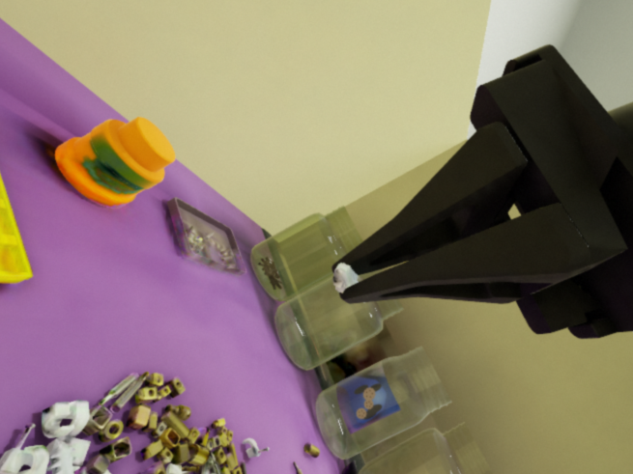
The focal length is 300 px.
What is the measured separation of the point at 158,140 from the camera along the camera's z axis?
0.25m

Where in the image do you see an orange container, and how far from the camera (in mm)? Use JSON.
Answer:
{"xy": [128, 163], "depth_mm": 229}

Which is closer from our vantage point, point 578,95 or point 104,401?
point 578,95

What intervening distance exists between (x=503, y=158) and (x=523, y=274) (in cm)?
3.7

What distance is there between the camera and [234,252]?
407 millimetres

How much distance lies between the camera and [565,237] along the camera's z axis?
2.98 inches

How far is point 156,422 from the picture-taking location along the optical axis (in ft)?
0.58

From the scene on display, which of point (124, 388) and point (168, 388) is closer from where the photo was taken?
point (124, 388)

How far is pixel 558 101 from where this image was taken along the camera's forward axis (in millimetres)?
92

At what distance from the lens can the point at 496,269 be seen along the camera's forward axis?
0.08 metres

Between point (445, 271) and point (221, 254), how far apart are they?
0.32 metres

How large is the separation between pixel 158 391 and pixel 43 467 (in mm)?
72

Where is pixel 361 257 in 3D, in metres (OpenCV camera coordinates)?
(0.019, 0.009, 0.114)

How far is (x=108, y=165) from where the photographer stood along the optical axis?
0.745ft

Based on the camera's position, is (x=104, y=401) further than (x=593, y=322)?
Yes

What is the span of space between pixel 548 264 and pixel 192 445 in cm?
21.6

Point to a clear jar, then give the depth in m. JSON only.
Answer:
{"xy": [305, 337], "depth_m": 0.379}

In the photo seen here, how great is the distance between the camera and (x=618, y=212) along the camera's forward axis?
0.280ft

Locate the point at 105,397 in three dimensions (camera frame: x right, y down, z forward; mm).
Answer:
(-109, 86, 165)
